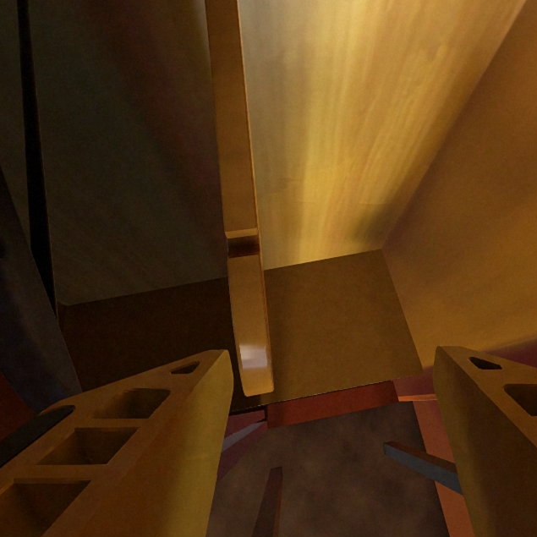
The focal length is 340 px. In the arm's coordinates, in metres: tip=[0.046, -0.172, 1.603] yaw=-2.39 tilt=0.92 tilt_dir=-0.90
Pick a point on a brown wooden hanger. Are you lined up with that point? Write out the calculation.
Brown wooden hanger: at (249, 264)
Where the gripper would land if it went straight down: (291, 402)
Error right in the image ≈ -0.029 m
Error up in the image ≈ 0.045 m
Image right, in the arm's axes = (cos(yaw), sin(yaw)) = (cos(-2.39), sin(-2.39)) = (-0.731, -0.683)
Image up, in the arm's axes = (-sin(yaw), cos(yaw)) = (0.683, -0.731)
Move = error right × image right + error up × image up = -0.029 × (-0.731, -0.683) + 0.045 × (0.683, -0.731) = (0.052, -0.013) m
Goal = tip + move = (0.046, -0.172) + (0.052, -0.013) = (0.098, -0.185) m
Length of the move = √(0.052² + (-0.013)²) = 0.054 m
Lined up (within 0.02 m)? 0.054 ≥ 0.02, so no
